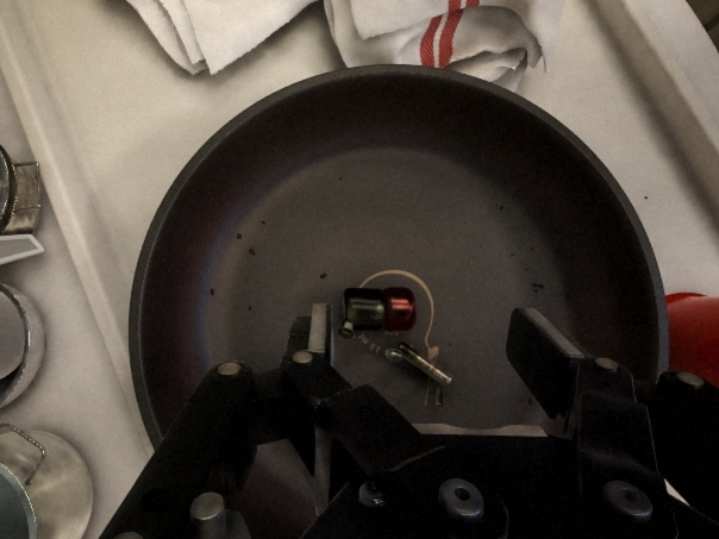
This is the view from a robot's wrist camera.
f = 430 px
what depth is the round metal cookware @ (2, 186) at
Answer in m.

about 0.262 m

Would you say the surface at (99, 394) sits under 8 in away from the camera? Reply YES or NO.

NO

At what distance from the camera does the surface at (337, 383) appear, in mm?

about 106 mm

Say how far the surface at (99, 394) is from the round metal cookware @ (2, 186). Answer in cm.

about 14.9 cm

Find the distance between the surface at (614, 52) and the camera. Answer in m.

about 0.347 m

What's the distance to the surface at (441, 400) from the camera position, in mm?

about 276 mm

